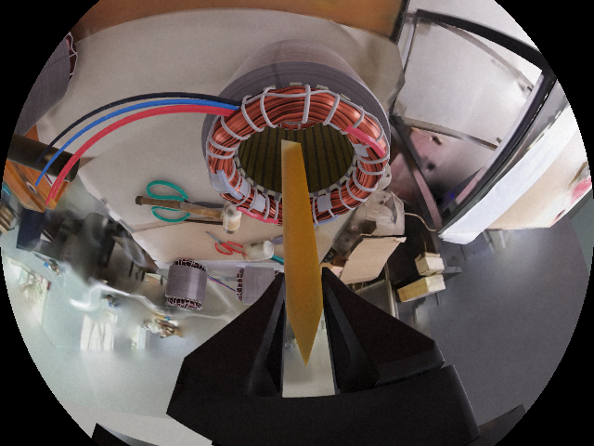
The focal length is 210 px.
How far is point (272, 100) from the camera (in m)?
0.09
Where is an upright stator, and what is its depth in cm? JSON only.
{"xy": [192, 282], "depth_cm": 65.5}
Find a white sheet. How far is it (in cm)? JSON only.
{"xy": [511, 182], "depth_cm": 32.0}
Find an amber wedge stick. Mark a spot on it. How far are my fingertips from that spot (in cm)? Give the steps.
Where the fingertips would meet: pixel (303, 278), depth ≈ 11.2 cm
Amber wedge stick: pixel (299, 206), depth ≈ 13.5 cm
Ahead = object depth - fingertip depth = 13.5 - 11.2 = 2.3 cm
Right of the fingertips ≈ -0.2 cm
Down from the fingertips ≈ -4.2 cm
Straight-line distance = √(ahead² + right² + down²) = √(2.3² + (-0.2)² + (-4.2)²) = 4.8 cm
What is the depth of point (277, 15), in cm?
13.4
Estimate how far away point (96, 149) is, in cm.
23.7
